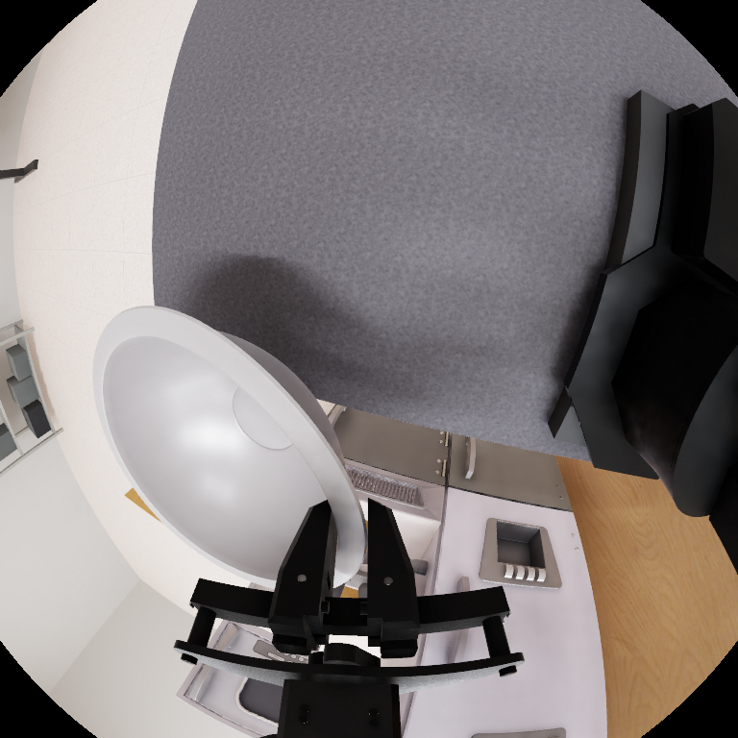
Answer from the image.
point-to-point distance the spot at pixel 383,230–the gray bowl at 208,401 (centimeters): 15
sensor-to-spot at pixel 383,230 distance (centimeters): 16
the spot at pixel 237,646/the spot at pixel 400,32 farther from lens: spot at pixel 237,646
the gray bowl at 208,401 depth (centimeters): 19
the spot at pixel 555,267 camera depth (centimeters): 14
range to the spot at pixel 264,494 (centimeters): 19
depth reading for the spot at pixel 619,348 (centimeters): 13
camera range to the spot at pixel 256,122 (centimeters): 15
